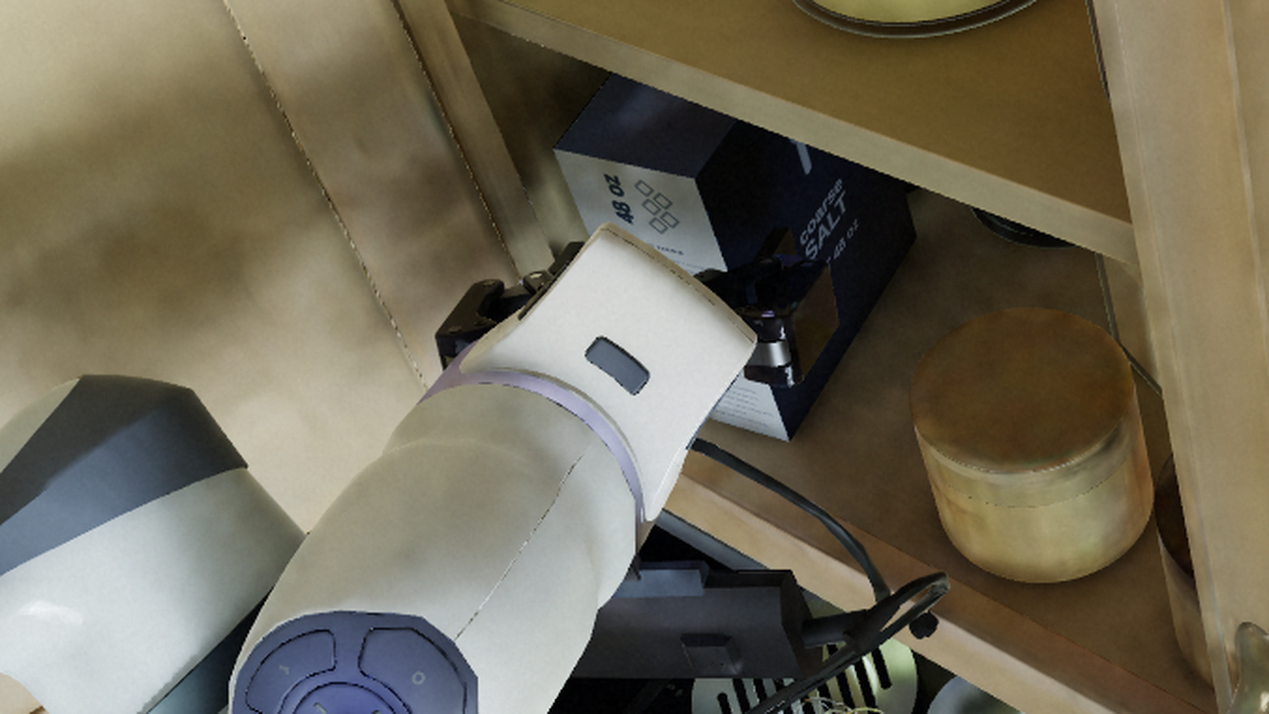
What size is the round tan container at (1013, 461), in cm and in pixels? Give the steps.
True size ≈ 10.9 cm
Opposite edges: (1004, 309), (1058, 580)
Size in the image = √((1058 - 1004)² + (580 - 309)²) = 276 px
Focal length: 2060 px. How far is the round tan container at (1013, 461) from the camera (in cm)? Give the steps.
Distance = focal length × true size / size in the image = 2060 × 10.9 / 276 = 81.4 cm
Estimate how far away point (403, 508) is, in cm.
58.3
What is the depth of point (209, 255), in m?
0.816
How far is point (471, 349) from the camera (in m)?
0.694
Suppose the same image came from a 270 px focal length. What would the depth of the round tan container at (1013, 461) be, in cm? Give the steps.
Distance = focal length × true size / size in the image = 270 × 10.9 / 276 = 10.7 cm
